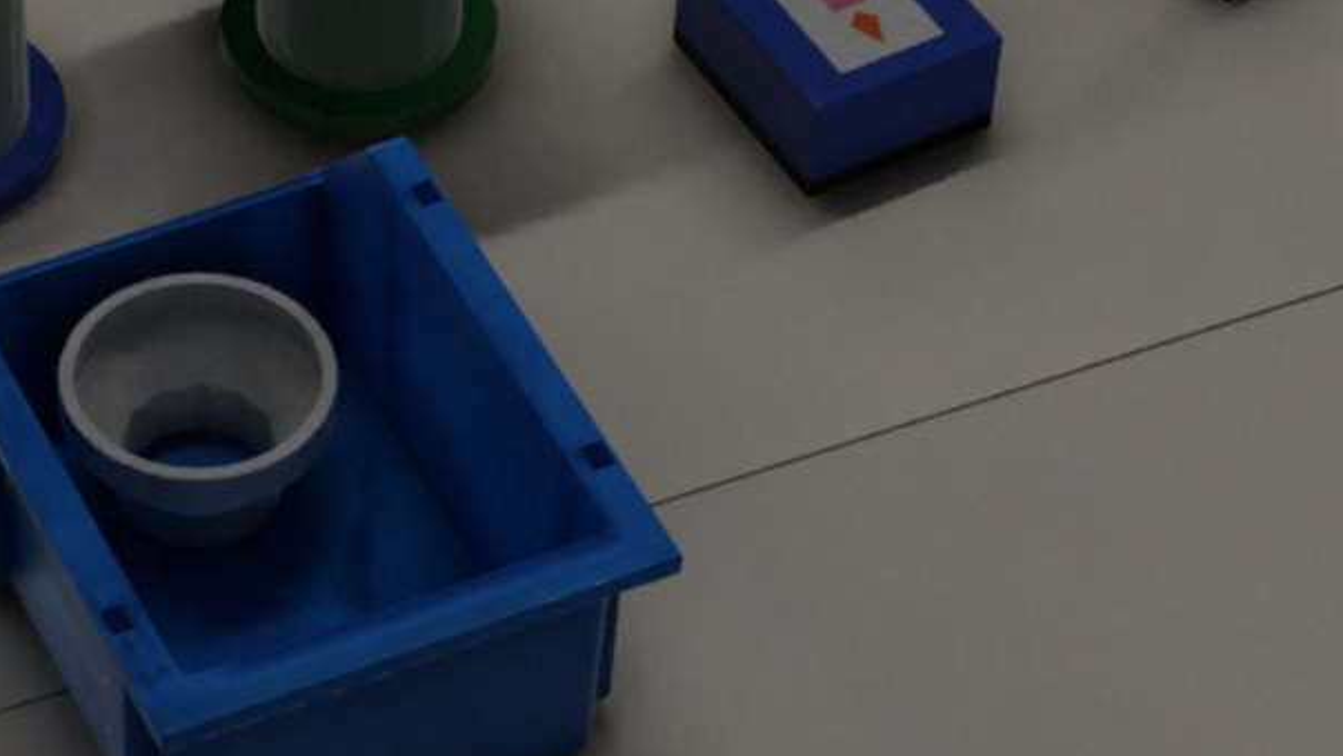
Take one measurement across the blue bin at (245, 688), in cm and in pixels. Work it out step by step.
Physical span ≈ 13.4 cm
Edges: (31, 617), (566, 381)
Apparent span = √((566 - 31)² + (617 - 381)²) = 585 px
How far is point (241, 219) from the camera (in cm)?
125.9
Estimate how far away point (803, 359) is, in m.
1.29
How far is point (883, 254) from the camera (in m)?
1.31
